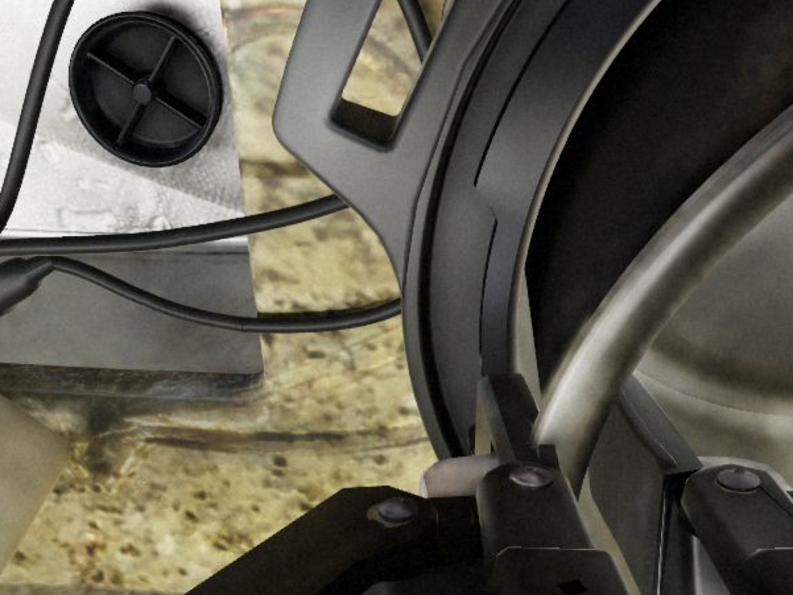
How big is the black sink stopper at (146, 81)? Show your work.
Actual size ≈ 8.5 cm
Endpoints: (146, 10), (146, 167)
Apparent size = 167 − 10 = 157 px
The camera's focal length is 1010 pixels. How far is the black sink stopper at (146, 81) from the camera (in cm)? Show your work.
Distance = focal length × actual size ÷ apparent size = 1010 × 8.5 ÷ 157 = 54.7 cm
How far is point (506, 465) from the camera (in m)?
0.129
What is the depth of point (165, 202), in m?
0.588
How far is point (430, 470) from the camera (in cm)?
14.2
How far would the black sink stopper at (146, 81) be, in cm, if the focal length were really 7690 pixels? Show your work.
Distance = focal length × actual size ÷ apparent size = 7690 × 8.5 ÷ 157 = 416.3 cm
